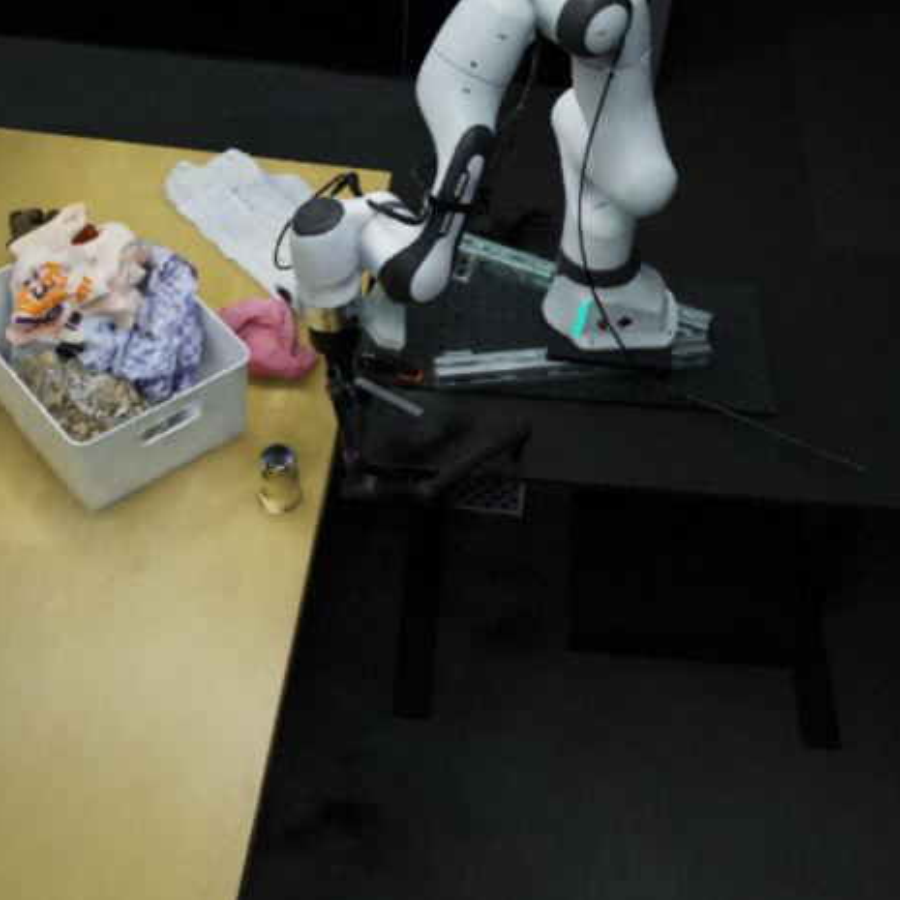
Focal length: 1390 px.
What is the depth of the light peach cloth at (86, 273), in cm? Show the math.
Physical size: about 19.1 cm
Edge pixels: (10, 252), (135, 287)
Size in the image = sqrt((135 - 10)^2 + (287 - 252)^2) = 130 px
Depth = focal length * physical size / size in the image = 1390 * 19.1 / 130 = 204.2 cm
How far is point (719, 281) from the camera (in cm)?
248.0
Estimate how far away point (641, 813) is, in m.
2.519
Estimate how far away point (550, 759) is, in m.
2.579
